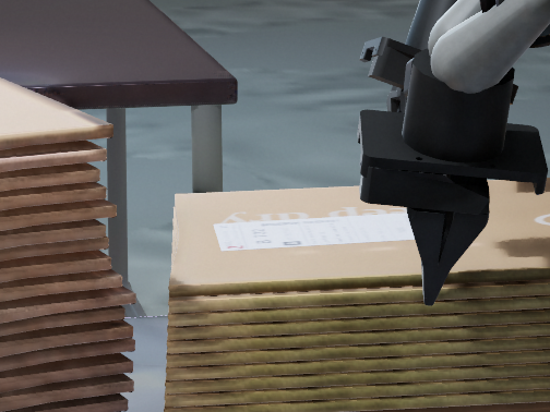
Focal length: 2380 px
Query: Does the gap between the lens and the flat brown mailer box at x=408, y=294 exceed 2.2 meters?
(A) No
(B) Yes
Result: A
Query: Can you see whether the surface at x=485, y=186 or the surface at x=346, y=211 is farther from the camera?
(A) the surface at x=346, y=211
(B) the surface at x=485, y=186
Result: A
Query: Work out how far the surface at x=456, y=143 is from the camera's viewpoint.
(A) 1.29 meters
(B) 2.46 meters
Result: A
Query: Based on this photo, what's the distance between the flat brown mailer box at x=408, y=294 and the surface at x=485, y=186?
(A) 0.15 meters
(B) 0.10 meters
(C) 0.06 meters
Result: B
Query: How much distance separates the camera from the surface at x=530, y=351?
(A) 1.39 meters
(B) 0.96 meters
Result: A
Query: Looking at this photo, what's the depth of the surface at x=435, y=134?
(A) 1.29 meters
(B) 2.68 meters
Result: A
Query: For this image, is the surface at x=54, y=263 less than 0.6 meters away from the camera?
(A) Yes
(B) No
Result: B
